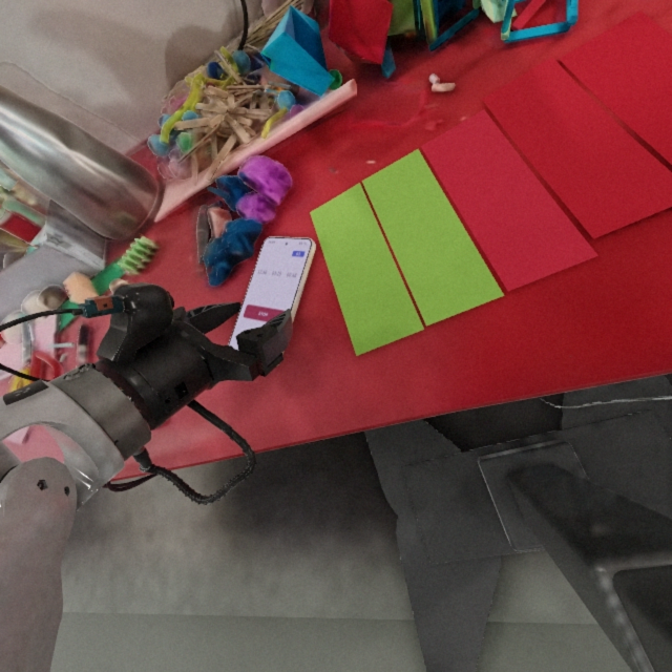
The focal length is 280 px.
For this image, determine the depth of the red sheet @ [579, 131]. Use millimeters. 274 mm.
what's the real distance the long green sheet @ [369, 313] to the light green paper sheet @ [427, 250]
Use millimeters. 91 mm.
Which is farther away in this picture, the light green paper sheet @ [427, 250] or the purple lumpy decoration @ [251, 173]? The purple lumpy decoration.
